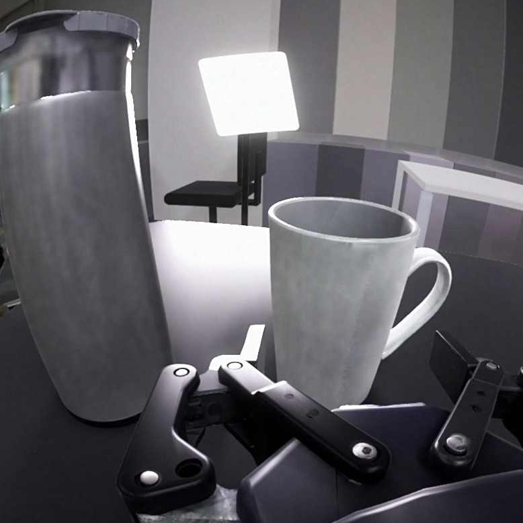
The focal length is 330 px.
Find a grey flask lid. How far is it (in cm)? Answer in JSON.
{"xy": [118, 26], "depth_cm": 10.5}
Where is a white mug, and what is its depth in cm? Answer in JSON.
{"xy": [353, 296], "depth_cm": 16.0}
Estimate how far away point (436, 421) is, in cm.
8.8
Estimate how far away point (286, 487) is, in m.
0.07
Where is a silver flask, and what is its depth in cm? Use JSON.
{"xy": [119, 336], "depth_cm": 16.4}
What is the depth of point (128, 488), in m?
0.06
